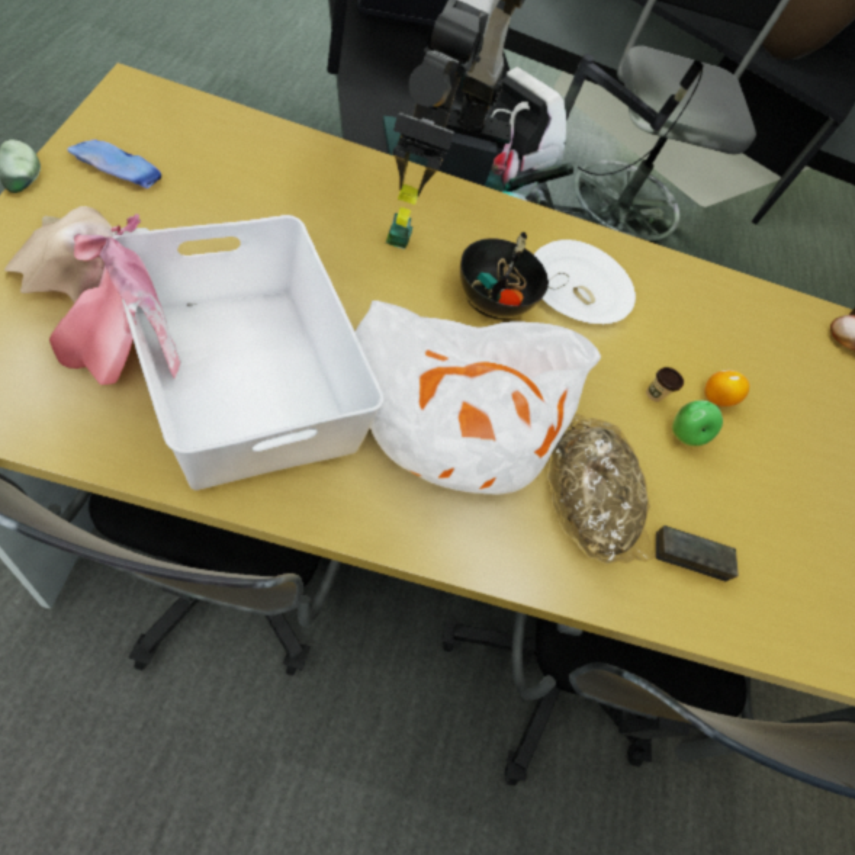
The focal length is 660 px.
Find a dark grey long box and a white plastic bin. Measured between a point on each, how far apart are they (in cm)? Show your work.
Dark grey long box: pixel (684, 553), depth ~ 103.3 cm
White plastic bin: pixel (267, 398), depth ~ 103.8 cm
Gap in the image plane ~ 70.2 cm
Depth gap = 103.8 - 103.3 = 0.5 cm
Straight-line distance = sqrt(gap in the image plane**2 + depth gap**2) = sqrt(70.2**2 + 0.5**2) = 70.2 cm
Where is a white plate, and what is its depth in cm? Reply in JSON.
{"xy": [595, 273], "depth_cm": 137.0}
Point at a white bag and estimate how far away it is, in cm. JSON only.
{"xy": [505, 386], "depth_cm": 96.9}
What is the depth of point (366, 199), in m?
1.328
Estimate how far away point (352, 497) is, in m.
0.986
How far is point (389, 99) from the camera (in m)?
1.755
